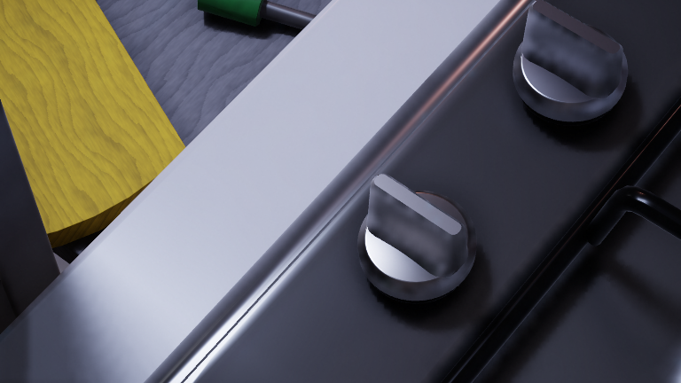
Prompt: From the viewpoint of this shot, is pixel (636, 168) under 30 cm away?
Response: no

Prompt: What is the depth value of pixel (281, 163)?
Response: 56.6 cm

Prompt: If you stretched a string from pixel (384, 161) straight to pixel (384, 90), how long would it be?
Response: 3.5 cm

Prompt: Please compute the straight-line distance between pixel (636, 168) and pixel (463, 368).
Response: 8.8 cm

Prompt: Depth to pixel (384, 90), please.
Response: 58.0 cm

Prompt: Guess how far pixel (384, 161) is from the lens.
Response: 55.5 cm

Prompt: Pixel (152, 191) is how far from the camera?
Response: 56.2 cm

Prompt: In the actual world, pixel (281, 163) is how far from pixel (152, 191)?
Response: 4.3 cm

